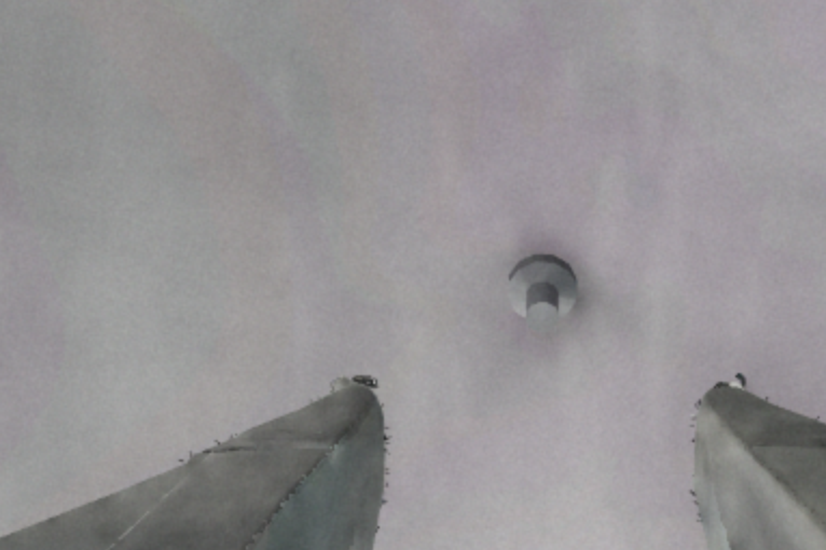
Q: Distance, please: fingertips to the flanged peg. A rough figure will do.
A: Measured at the fingertips, my distance to the flanged peg is 3 cm.
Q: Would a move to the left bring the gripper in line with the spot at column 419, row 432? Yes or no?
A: yes
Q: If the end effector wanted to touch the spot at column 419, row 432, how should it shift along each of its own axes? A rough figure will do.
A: In the gripper's frame, the offset from the fingertips to the spot at column 419, row 432 is 2 cm left, 2 cm down and 3 cm forward.
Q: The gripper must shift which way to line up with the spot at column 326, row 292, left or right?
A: With respect to the fingers, the spot at column 326, row 292 is located on the left.
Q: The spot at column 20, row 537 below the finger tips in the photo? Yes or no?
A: Yes.
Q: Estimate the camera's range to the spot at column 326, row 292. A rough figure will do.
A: Relative to the camera, the spot at column 326, row 292 sits at a depth of 19 cm.
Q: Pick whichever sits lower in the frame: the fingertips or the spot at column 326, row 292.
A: The fingertips are lower in the frame.
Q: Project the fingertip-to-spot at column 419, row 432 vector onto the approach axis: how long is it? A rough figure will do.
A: The approach-axis offset between the TCP and the spot at column 419, row 432 is 3 cm.
